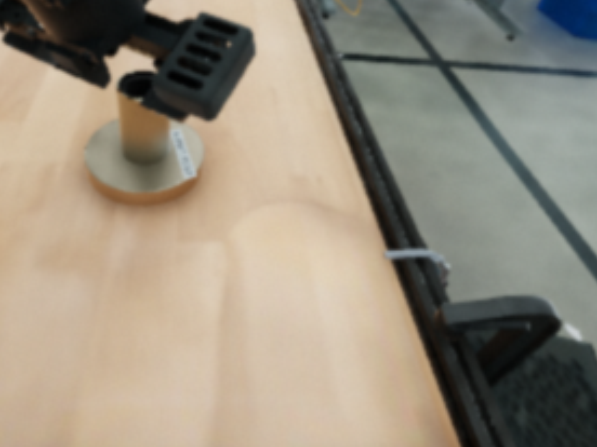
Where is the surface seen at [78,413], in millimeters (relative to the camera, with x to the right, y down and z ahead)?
(-118, 94, 250)

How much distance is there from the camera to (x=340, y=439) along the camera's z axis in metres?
0.28

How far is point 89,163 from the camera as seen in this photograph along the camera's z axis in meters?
0.33

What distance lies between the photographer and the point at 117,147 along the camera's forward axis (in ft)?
1.13

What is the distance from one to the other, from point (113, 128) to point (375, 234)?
0.765 ft

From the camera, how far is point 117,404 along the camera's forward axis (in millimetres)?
257

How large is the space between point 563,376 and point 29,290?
0.64 meters

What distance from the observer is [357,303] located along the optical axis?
0.33 meters

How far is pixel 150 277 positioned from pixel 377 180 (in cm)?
19.4

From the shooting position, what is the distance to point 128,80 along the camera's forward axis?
307 mm

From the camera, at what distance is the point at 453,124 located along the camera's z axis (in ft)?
6.53

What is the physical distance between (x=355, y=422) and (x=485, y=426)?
0.225ft

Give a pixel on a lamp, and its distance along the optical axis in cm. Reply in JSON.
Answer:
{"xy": [128, 143], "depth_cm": 32.3}

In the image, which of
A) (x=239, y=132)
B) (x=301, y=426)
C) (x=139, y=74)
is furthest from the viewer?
(x=239, y=132)

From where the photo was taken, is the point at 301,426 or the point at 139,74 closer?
the point at 301,426

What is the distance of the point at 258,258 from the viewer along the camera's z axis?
332mm

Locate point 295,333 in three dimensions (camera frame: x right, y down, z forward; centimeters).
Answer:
(-0.6, 6.2, 30.5)
